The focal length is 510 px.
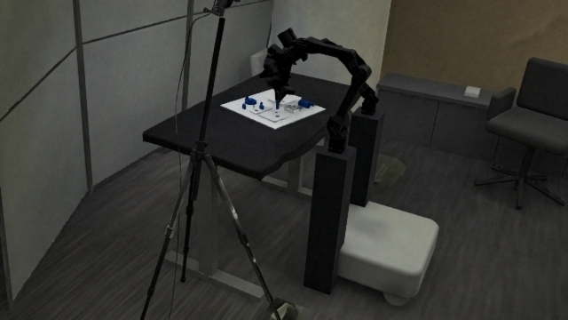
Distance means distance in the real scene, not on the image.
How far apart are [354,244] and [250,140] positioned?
0.74 metres

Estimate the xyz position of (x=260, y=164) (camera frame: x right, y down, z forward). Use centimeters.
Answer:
(-9.5, 1.6, 206.3)

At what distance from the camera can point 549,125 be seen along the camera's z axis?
325.4 cm

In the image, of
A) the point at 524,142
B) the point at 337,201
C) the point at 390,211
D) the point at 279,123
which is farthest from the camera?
the point at 524,142

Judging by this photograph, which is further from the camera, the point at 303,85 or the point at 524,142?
the point at 524,142

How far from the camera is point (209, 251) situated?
244.3cm

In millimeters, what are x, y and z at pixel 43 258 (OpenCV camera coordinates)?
(-1203, 490, 2540)

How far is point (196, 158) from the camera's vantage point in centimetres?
186.0

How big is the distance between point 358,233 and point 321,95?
784 mm

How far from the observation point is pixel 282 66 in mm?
2143

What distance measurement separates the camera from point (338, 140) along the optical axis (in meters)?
2.15

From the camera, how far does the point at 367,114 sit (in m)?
2.60

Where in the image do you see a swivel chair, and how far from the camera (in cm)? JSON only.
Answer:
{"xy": [524, 121], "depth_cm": 329.6}

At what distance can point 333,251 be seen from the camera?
2.36 metres

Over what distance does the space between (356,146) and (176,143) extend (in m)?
0.97

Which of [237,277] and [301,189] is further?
[301,189]

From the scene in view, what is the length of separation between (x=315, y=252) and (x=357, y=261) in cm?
20.5

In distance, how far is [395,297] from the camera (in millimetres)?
2416

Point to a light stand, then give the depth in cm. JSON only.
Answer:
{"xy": [199, 155], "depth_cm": 185.8}
